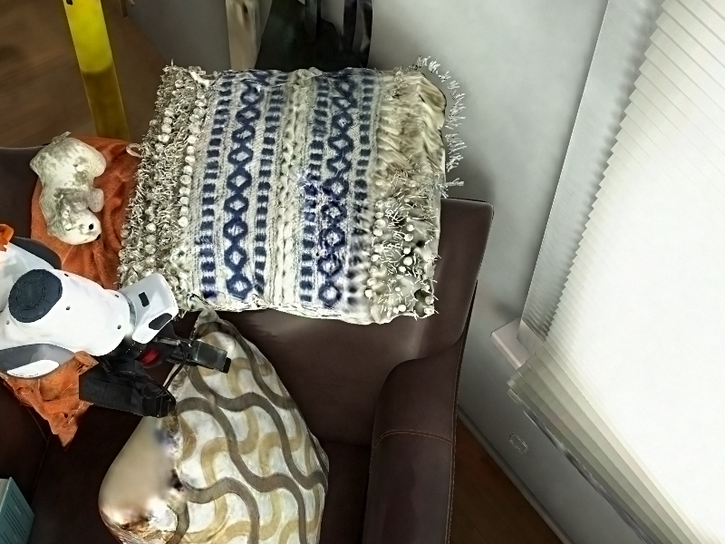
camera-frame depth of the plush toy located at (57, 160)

Estimated at 5.4 feet.

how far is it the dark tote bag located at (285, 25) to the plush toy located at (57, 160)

2.3 feet

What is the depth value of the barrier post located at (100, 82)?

I'd say 6.6 feet.

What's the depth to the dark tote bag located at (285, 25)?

7.1 feet or so.

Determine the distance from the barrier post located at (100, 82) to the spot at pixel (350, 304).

They're about 2.6 feet apart.

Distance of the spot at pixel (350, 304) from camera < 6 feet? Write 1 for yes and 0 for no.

1

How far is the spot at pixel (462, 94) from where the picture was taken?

It's 5.8 feet away.

